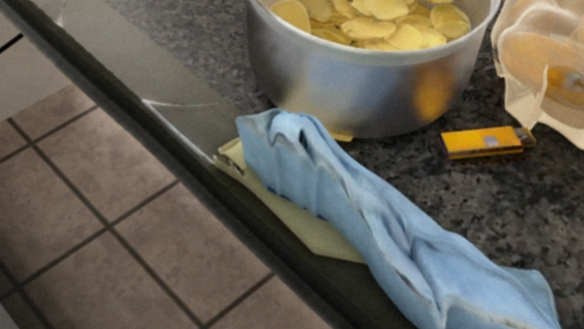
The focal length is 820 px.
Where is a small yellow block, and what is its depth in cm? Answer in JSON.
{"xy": [510, 136], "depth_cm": 79.8}
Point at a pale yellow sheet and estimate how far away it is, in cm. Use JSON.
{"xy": [336, 247], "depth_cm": 70.6}
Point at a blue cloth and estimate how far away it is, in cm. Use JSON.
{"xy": [376, 223], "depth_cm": 66.3}
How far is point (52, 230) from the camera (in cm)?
184.0
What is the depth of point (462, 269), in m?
0.65
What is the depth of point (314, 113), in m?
0.79
